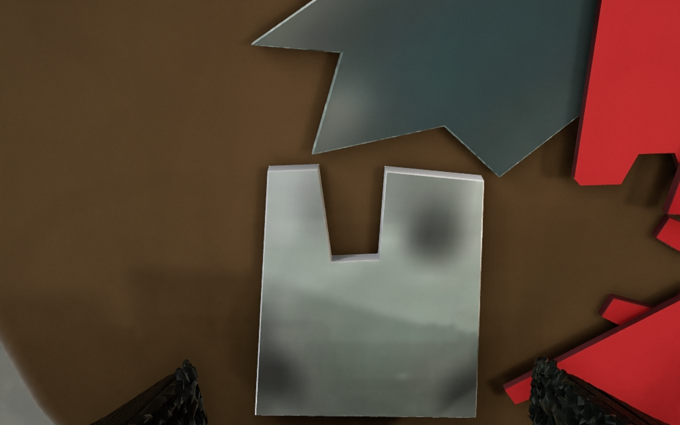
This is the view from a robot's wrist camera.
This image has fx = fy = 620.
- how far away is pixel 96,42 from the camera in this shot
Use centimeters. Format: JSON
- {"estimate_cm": 12.1}
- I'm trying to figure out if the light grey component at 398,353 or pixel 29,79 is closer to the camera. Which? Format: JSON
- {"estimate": "pixel 29,79"}
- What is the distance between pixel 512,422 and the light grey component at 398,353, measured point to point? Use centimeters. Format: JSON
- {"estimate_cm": 3.9}
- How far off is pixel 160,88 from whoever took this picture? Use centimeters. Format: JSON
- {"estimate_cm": 12.5}
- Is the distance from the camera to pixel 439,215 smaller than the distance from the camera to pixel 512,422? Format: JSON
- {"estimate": true}
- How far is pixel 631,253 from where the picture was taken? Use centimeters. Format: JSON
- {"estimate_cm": 14.0}
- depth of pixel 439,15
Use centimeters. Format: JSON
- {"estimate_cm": 11.6}
